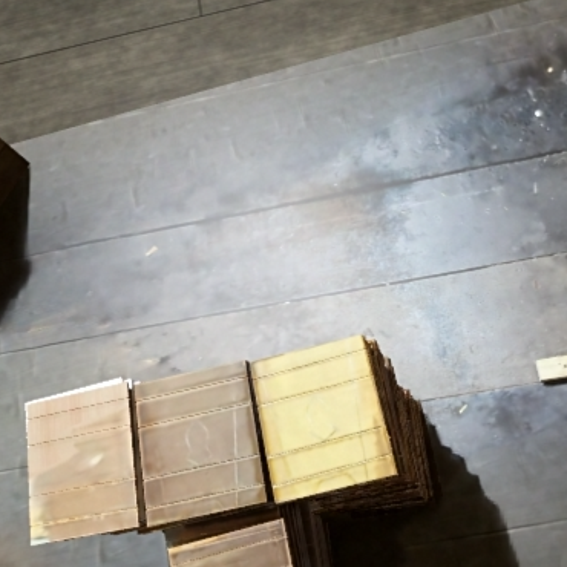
### Say which is more distant from the camera: the pinkish-tan panel at (66, 432) or the surface at (132, 138).
The surface at (132, 138).

### Distance, the pinkish-tan panel at (66, 432) to the surface at (429, 140)?
73.3 cm.

### Distance from the surface at (555, 215) to the surface at (229, 442)?
65.1 cm.

### What's the depth of the surface at (229, 442) in this frame?
77.8 cm.

### Could you check which is nearer to the camera, the surface at (252, 435) or the surface at (429, 140)?
The surface at (252, 435).

